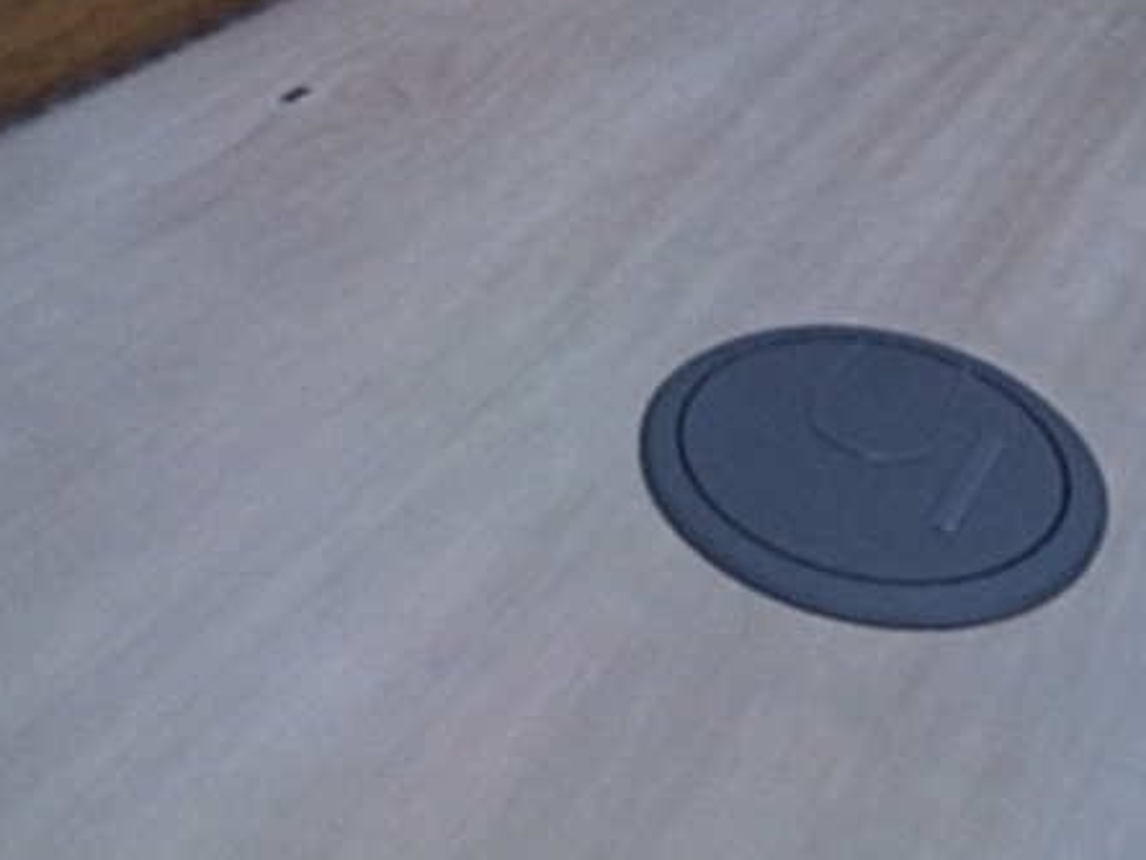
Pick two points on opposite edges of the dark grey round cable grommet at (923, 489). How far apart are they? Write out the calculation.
Physical span ~ 4.8 cm
Edges: (641, 419), (1104, 535)
Apparent span = sqrt((1104 - 641)**2 + (535 - 419)**2) = 477 px
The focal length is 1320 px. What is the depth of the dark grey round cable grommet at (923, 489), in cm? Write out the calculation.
Depth = focal length * physical span / apparent span = 1320 * 4.8 / 477 = 13.3 cm
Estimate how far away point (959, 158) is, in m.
0.198
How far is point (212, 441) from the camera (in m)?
0.148
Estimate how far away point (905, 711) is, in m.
0.117
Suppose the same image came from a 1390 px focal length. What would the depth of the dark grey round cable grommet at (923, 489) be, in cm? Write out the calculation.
Depth = focal length * physical span / apparent span = 1390 * 4.8 / 477 = 14.0 cm
